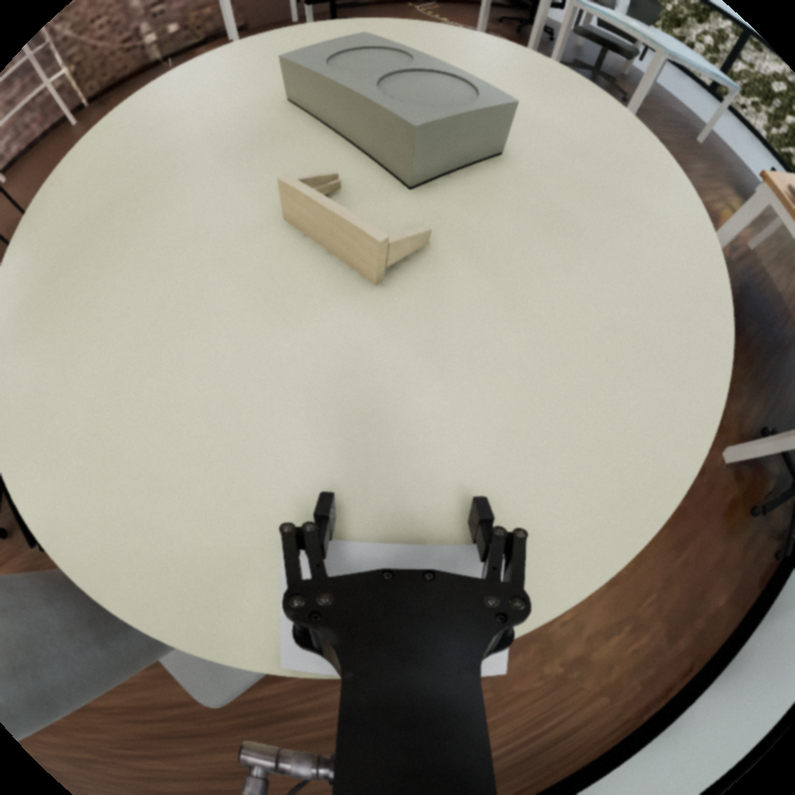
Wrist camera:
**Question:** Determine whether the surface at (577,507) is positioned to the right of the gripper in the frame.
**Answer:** yes

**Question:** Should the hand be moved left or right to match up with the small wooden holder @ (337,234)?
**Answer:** left

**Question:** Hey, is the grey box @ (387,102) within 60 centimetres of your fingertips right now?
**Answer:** yes

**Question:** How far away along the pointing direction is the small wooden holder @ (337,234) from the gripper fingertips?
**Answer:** 10.7 centimetres

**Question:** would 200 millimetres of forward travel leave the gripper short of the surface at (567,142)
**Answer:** yes

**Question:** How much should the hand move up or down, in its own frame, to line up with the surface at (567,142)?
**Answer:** up by 27.2 centimetres

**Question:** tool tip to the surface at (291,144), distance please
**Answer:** 34.9 centimetres

